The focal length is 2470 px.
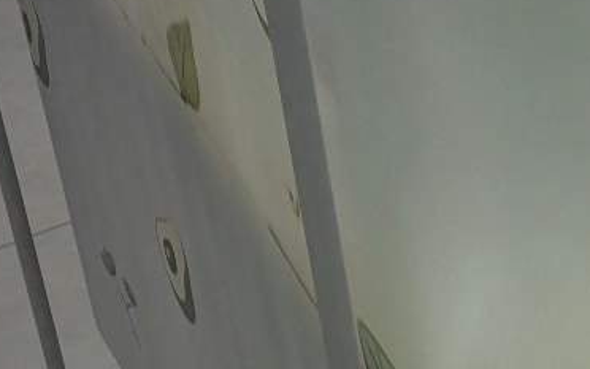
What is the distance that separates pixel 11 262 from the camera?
9.109 ft

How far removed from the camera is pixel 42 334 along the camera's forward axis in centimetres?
217.4

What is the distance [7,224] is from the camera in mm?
2844

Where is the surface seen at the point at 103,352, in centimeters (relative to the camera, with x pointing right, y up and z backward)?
(-20.1, -17.7, -260.7)

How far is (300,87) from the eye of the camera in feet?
3.523

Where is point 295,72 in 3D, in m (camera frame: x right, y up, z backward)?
(0.000, 0.049, -1.069)

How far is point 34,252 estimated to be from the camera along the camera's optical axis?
6.988ft

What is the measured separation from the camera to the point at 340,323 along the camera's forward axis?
1.143m

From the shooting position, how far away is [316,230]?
3.657 ft

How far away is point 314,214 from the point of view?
1.110m

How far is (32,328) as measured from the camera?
2.662 metres
